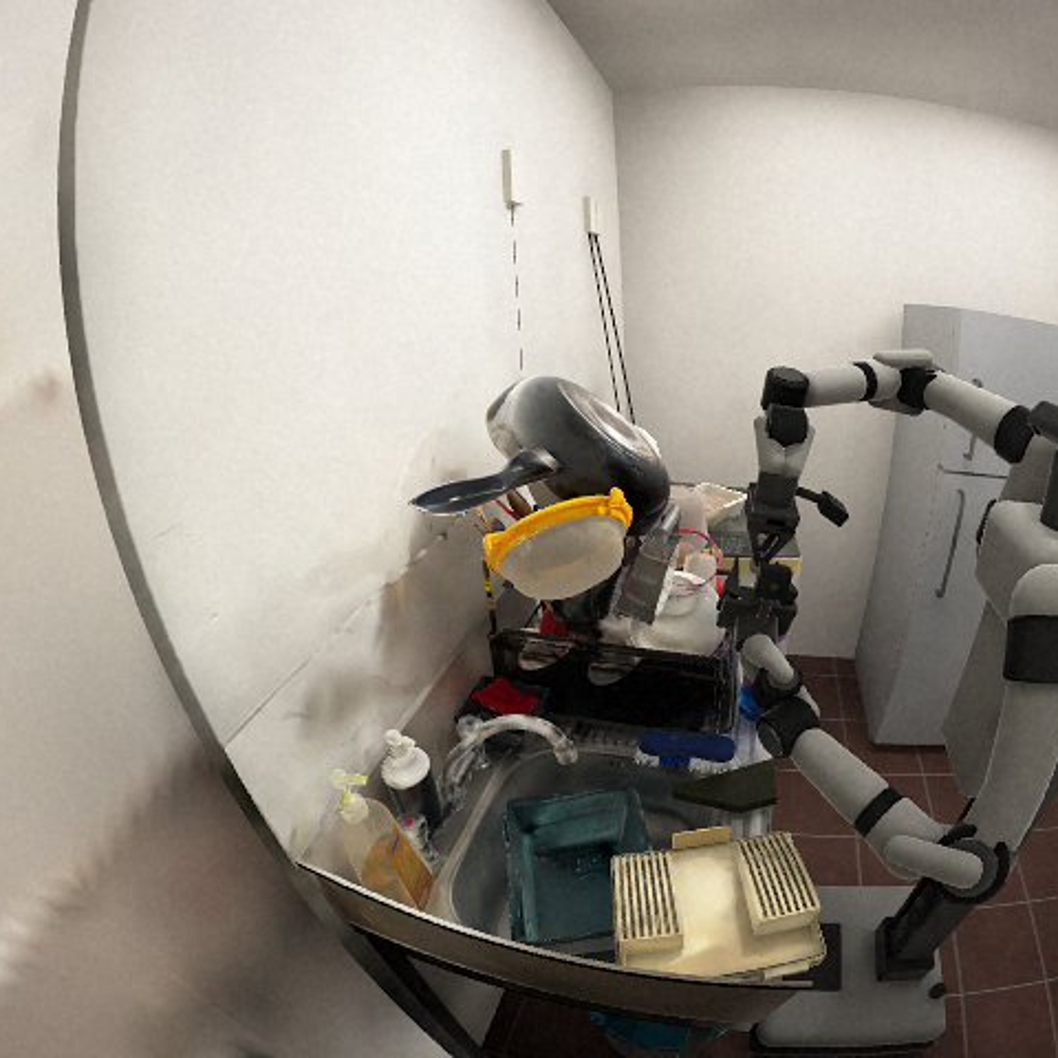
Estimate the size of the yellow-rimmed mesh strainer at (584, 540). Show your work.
True size ≈ 16.9 cm
Endpoints: (504, 577), (632, 518)
Apparent size = √((632 - 504)² + (577 - 518)²) = 141 px
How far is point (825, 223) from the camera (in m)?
1.740
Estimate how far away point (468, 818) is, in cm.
75.0
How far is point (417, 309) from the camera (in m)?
0.725
